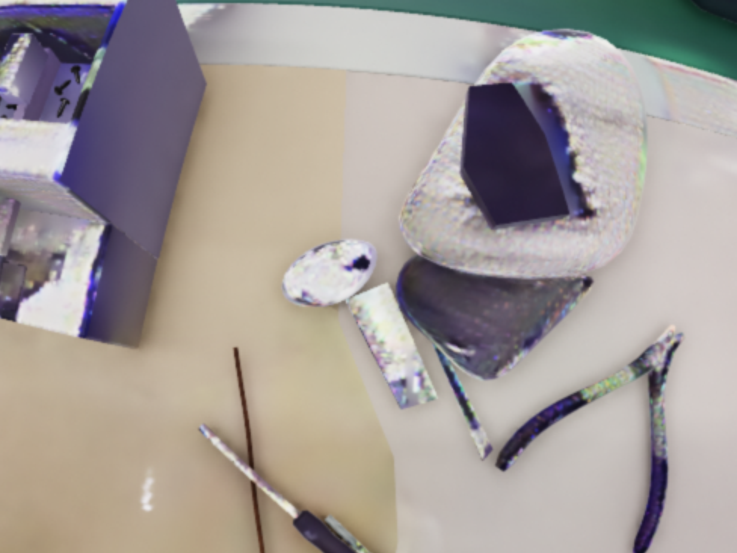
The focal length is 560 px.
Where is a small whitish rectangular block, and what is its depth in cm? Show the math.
Position in the image: (400, 367)
Edges: (367, 291), (417, 404)
Size in pixels = √((417 − 367)² + (404 − 291)²) = 124 px
True size ≈ 6.8 cm
Depth = focal length × true size / size in pixels = 560 × 6.8 / 124 = 30.7 cm
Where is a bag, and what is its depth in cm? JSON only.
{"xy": [550, 109], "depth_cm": 29.1}
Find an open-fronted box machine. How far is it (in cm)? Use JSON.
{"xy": [83, 230], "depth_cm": 23.6}
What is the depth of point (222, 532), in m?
0.29
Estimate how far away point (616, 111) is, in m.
0.30
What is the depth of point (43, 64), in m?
0.23
